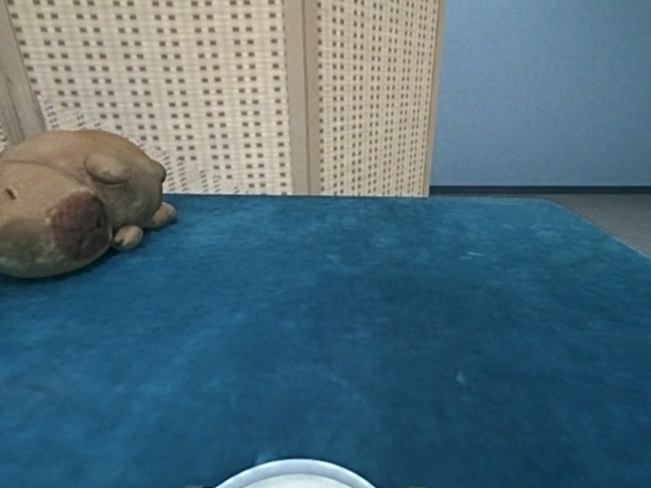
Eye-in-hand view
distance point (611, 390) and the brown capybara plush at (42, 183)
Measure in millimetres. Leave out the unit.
441
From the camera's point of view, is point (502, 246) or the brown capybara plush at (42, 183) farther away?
point (502, 246)
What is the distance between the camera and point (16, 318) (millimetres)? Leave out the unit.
304
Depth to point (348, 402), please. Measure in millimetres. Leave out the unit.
215
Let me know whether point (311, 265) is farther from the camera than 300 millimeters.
Yep
